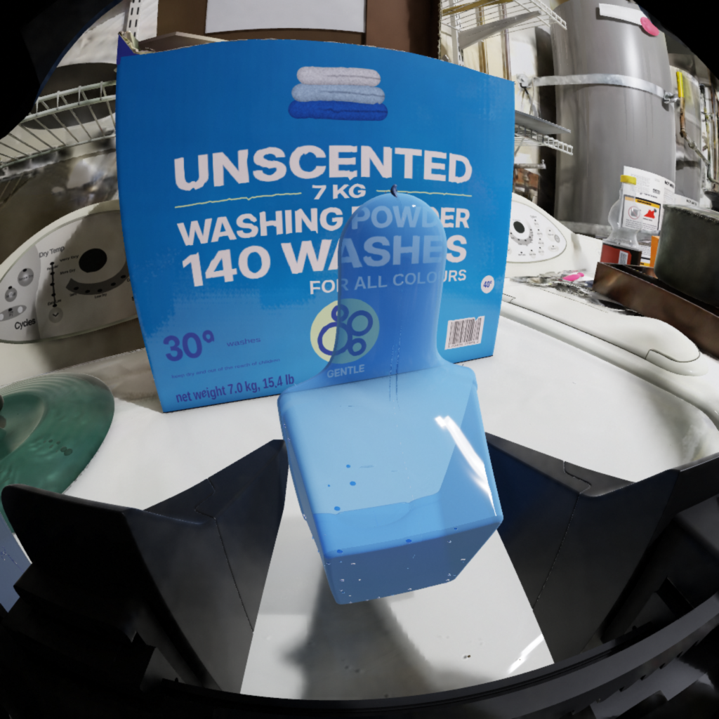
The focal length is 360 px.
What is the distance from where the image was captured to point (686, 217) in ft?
1.065

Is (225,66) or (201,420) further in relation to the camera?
(201,420)

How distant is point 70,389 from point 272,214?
234 millimetres

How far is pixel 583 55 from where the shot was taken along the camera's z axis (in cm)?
70.0

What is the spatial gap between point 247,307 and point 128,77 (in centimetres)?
17.3

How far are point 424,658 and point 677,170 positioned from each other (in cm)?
188.0

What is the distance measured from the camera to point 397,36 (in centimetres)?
26.8

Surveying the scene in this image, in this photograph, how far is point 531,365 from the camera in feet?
0.990

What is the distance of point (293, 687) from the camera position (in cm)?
8.5

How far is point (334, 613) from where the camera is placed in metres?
0.114

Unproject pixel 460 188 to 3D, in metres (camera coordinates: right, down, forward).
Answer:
(0.073, -0.123, 0.231)

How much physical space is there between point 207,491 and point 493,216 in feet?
0.882

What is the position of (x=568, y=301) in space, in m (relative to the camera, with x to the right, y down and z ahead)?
(0.306, -0.085, 0.458)

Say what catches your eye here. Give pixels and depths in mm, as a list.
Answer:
- clear bottle (623,212): 557 mm
- blue measuring cup (366,485): 80 mm

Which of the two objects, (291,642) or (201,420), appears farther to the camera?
(201,420)

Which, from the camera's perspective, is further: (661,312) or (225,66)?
(661,312)

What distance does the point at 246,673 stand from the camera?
88mm

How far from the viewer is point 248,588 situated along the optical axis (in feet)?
0.214
